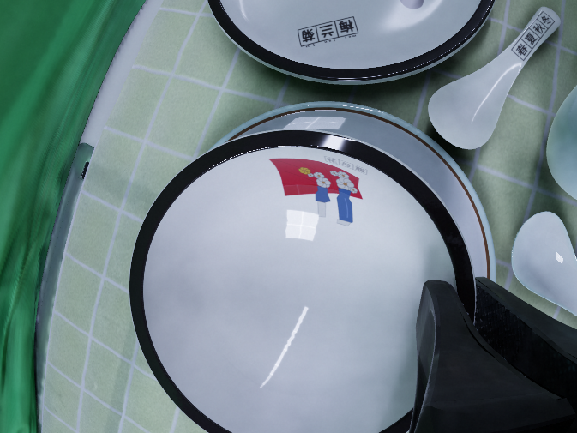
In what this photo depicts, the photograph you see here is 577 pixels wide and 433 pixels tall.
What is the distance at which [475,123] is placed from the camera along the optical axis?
188 millimetres

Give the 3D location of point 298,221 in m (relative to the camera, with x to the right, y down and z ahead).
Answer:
(0.004, 0.002, 0.152)

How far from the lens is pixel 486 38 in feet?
0.63

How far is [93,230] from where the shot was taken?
0.790 feet

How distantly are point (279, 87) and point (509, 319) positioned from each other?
179mm

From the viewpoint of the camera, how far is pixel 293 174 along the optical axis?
0.452 ft

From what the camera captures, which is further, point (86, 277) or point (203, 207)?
point (86, 277)

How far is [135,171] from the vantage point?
0.769 ft

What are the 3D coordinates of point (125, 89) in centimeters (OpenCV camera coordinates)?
(-11.4, -8.6, 24.0)

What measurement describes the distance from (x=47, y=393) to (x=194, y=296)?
22.4 cm

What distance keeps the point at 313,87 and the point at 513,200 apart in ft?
0.43

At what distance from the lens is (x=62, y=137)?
0.782 ft

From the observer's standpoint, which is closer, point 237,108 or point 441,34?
point 441,34

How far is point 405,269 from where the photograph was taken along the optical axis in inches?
5.38

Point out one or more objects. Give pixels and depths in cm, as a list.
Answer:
- plain white spoon (544, 252): 17.9 cm
- white bowl (321, 343): 15.2 cm

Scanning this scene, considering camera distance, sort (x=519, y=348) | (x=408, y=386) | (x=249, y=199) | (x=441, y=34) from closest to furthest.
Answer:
(x=519, y=348), (x=408, y=386), (x=249, y=199), (x=441, y=34)

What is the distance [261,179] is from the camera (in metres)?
0.14

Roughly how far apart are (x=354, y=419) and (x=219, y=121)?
0.583 feet
